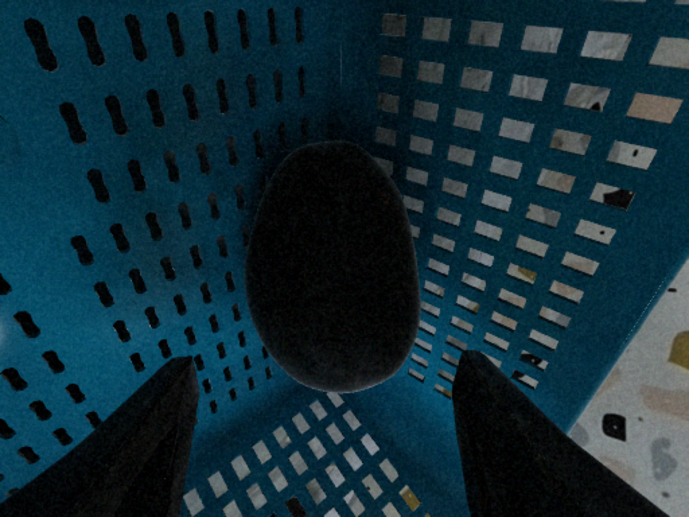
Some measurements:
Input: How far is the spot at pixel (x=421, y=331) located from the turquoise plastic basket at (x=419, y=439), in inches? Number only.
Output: 2.4
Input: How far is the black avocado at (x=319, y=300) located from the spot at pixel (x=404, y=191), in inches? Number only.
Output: 2.0
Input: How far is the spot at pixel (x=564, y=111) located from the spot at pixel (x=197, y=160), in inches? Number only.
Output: 3.8
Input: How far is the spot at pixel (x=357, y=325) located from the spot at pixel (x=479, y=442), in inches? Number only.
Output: 1.7
